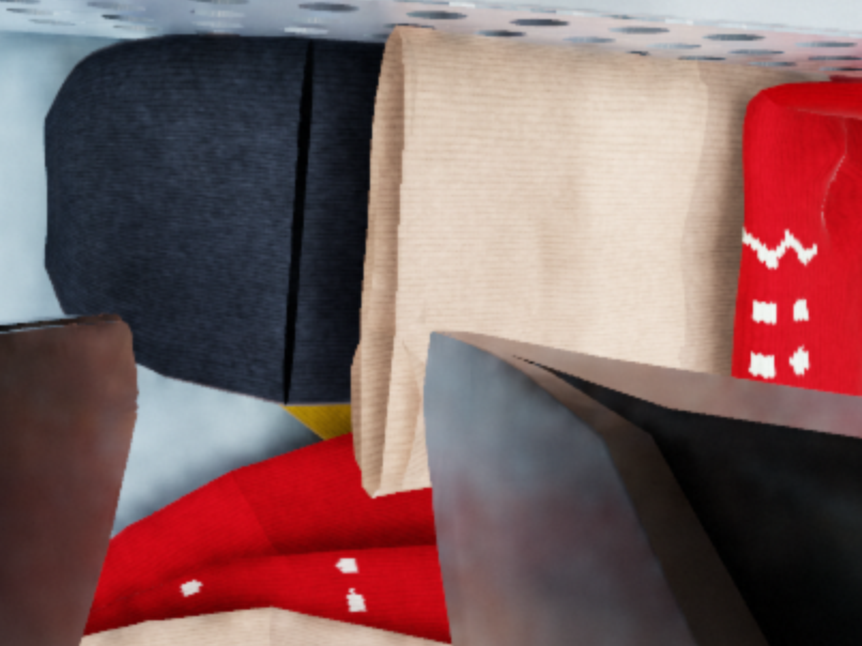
the point at column 830, row 368 left/right of gripper: right
claw tip to the point at column 268, row 129 distance: 7.1 cm
gripper advance to level with the point at column 830, row 368: 3.9 cm
